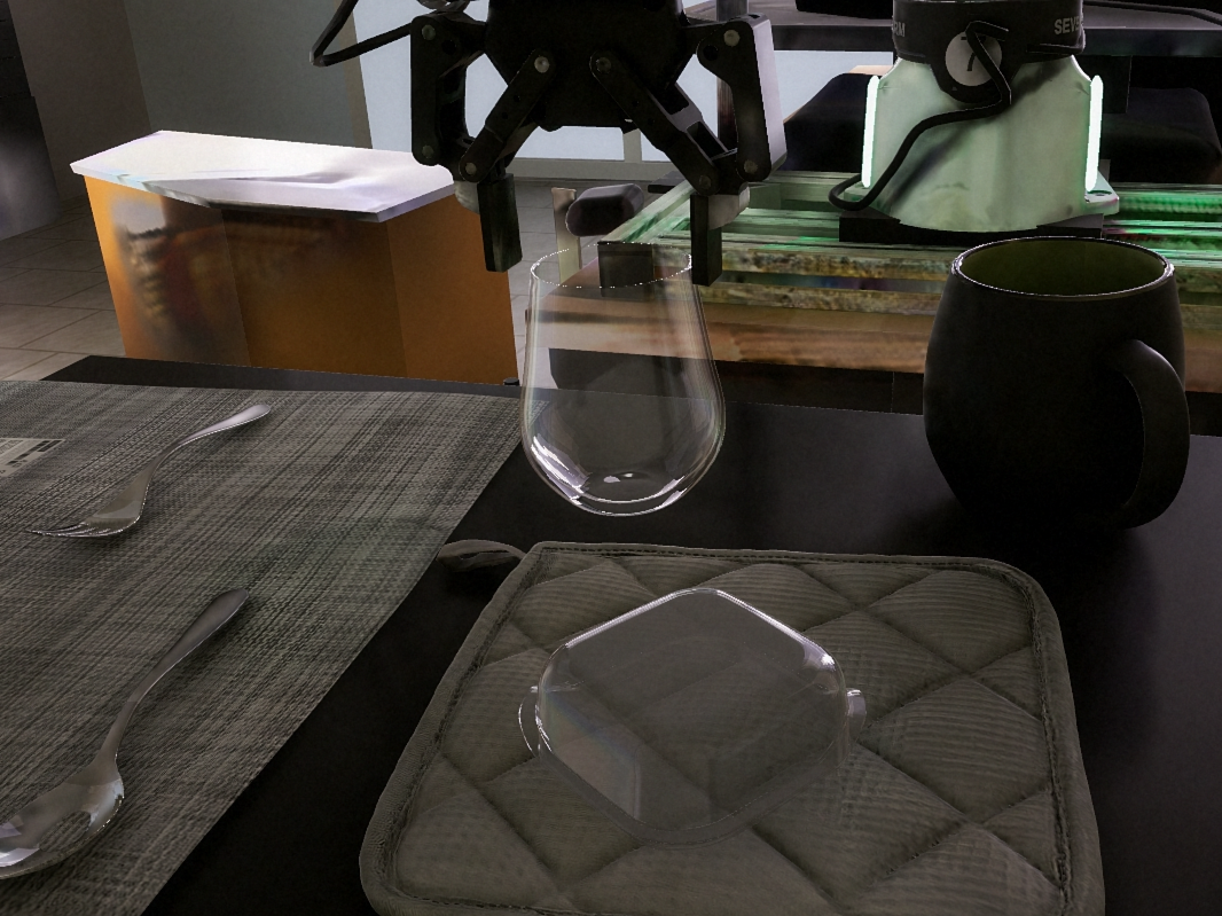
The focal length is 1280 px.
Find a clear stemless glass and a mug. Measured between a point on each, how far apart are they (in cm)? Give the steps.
Clear stemless glass: at (593, 343), depth ≈ 51.4 cm
Mug: at (1096, 367), depth ≈ 48.3 cm
Gap across the image ≈ 19.3 cm
Depth gap = 51.4 - 48.3 = 3.1 cm
Distance = √(gap across the image² + depth gap²) = √(19.3² + 3.1²) = 19.5 cm
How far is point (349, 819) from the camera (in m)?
0.39
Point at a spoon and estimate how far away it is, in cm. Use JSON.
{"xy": [95, 788], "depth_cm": 39.5}
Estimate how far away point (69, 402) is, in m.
0.70
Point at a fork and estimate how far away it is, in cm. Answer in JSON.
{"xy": [122, 513], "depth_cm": 57.1}
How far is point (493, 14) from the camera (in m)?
0.50
